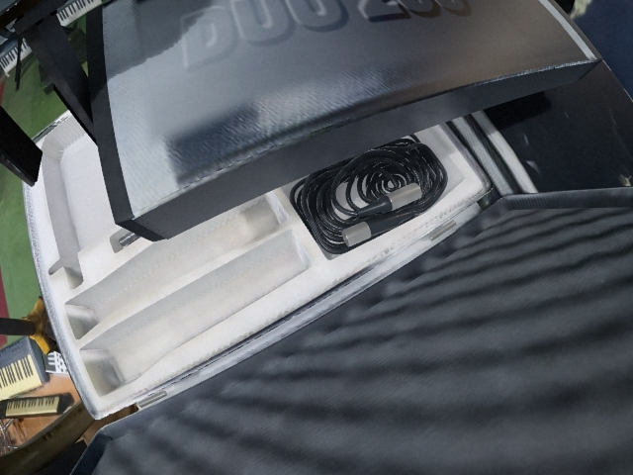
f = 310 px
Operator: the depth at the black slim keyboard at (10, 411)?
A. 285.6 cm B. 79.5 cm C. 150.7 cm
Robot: B
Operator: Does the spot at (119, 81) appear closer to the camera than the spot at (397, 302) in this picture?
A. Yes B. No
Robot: A
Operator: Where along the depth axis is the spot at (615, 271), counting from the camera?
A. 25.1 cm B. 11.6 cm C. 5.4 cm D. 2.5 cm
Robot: B
